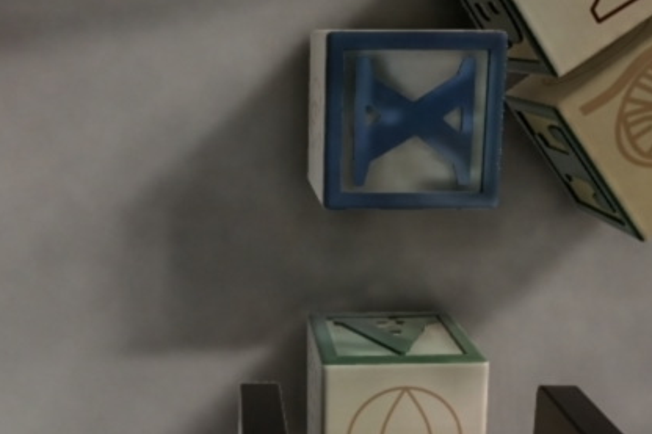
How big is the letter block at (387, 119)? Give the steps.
Physical size ≈ 3.6 cm
Edge pixels: (308, 119), (502, 119)
Apparent size = 502 - 308 = 194 px
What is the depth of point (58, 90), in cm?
17.9
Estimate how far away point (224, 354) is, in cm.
19.1
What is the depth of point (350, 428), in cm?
16.3
